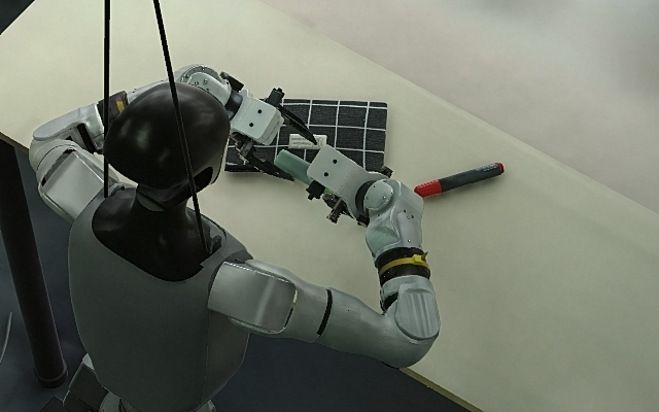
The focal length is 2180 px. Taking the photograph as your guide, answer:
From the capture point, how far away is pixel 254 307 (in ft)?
8.127

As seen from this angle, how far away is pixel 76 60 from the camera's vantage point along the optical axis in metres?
3.088

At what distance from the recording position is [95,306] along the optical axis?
257.9cm

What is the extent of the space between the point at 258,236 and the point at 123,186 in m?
0.387

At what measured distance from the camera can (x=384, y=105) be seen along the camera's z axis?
300.5cm

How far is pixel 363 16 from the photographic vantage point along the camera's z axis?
10.265 feet

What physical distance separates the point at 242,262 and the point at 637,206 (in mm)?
649

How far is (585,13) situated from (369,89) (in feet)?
1.118

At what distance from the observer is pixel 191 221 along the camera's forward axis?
2504 millimetres

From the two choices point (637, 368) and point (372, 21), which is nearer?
point (637, 368)

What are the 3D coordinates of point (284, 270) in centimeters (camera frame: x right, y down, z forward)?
(-5.1, 7.4, 249.5)

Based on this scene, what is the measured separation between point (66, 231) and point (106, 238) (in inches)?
54.79

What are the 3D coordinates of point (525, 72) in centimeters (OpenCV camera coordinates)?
(27.6, -18.8, 306.3)

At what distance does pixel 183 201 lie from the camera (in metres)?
2.466

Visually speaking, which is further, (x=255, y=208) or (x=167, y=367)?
(x=255, y=208)

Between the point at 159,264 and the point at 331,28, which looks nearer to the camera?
the point at 159,264

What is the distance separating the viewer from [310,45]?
3098 mm
